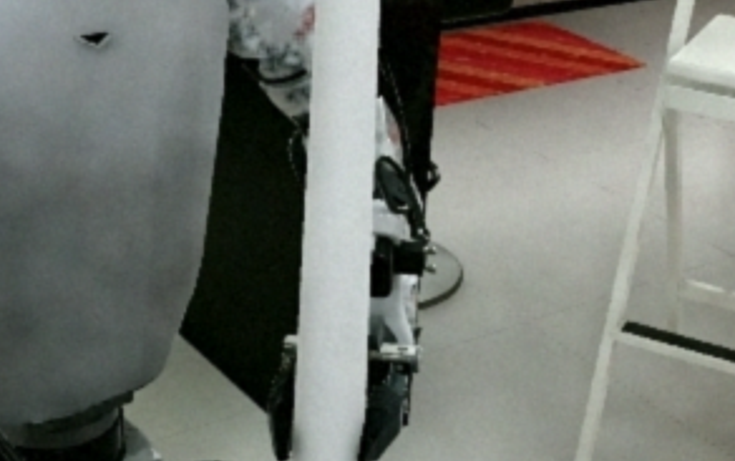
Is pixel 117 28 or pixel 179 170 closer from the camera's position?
pixel 117 28

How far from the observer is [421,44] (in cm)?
210.7

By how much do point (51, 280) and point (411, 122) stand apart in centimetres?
135.3

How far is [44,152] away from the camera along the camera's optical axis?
79.4 cm

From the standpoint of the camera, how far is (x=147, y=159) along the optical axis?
0.838 metres

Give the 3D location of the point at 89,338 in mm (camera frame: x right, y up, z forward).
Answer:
(-169, -66, 879)

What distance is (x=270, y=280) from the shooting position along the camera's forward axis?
2.321 metres

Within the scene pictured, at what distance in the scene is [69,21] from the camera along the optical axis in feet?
2.586

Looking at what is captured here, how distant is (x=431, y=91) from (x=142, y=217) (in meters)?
1.330

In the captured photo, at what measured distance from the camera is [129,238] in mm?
862

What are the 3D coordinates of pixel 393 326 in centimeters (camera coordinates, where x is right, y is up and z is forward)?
(1.6, -5.6, 83.9)

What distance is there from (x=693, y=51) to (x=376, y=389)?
149.3 centimetres

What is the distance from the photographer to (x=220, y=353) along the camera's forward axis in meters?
2.526

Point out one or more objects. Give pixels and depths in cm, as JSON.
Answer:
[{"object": "white table leg", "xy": [341, 122], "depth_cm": 67.4}]

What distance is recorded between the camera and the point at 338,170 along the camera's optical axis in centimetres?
68.4

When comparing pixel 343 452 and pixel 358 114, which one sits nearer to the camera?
pixel 358 114

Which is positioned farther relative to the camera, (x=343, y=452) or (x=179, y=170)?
(x=179, y=170)

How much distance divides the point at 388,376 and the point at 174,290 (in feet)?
0.614
